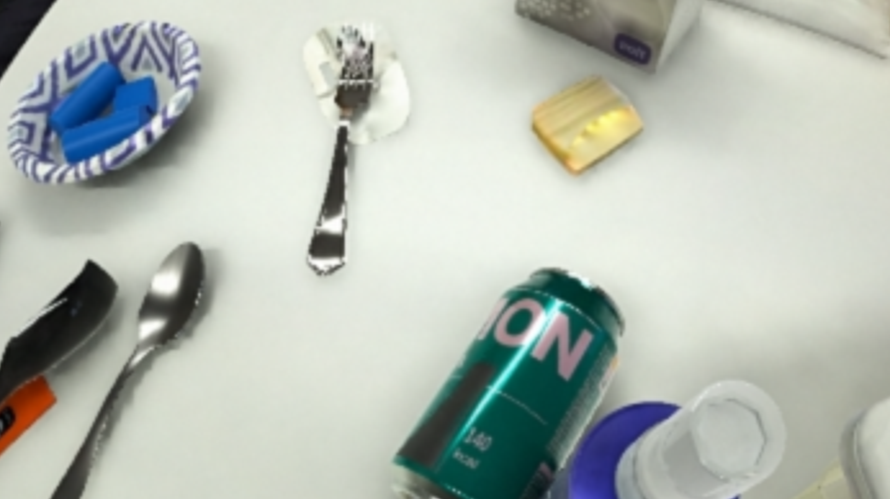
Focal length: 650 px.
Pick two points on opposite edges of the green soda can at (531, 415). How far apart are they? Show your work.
Physical span ~ 6.2 cm
Opposite edges: (455, 364), (575, 444)
Apparent span = sqrt((575 - 455)**2 + (444 - 364)**2) = 144 px
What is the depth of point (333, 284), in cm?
35.2
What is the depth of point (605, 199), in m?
0.375
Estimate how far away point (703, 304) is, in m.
0.347
